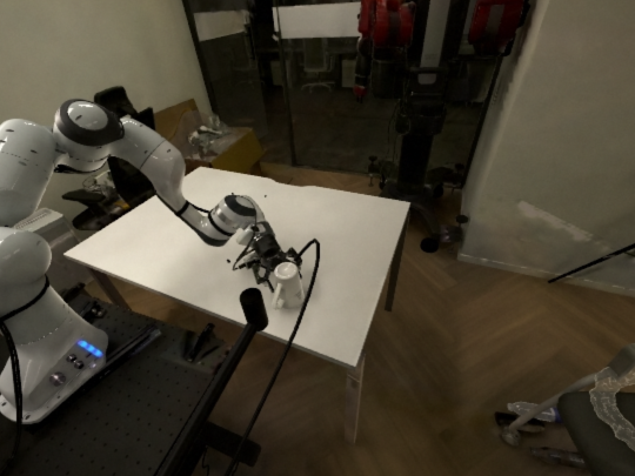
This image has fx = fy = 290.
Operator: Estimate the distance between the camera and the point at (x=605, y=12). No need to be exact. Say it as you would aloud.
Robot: One hundred nine centimetres.
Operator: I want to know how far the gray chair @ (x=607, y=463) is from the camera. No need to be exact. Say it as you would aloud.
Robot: Eighty centimetres.
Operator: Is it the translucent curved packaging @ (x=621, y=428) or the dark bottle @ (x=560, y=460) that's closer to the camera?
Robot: The translucent curved packaging.
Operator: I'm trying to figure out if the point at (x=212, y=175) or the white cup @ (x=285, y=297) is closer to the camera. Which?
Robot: The white cup @ (x=285, y=297).
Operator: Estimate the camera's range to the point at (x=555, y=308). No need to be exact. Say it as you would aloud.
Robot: One hundred sixty-seven centimetres.
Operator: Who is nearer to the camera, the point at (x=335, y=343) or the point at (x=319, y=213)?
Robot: The point at (x=335, y=343).
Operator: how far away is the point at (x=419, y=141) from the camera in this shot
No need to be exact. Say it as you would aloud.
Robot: One hundred ninety centimetres.
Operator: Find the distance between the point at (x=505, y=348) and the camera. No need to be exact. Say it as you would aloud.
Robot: One hundred fifty-one centimetres.
